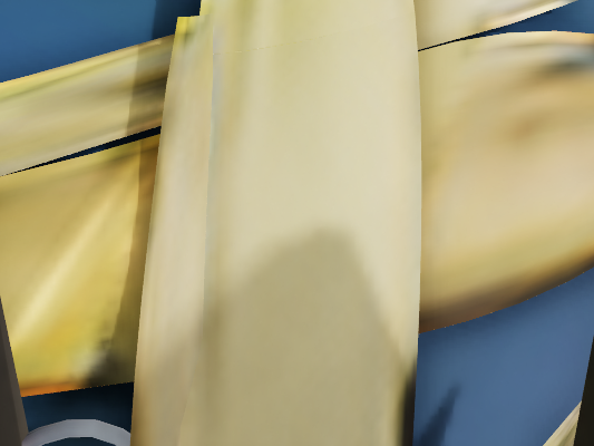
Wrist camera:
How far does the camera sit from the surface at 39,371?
Its depth is about 10.1 cm.

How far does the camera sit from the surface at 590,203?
Its depth is about 10.6 cm.

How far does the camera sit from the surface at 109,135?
Its depth is about 11.2 cm.

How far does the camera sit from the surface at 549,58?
Its depth is about 11.2 cm.

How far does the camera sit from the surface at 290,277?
Its depth is about 9.7 cm.

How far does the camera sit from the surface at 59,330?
Its depth is about 10.1 cm.

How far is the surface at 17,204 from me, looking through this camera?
Somewhere near 10.3 cm.

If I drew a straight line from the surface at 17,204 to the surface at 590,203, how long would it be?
~7.0 cm

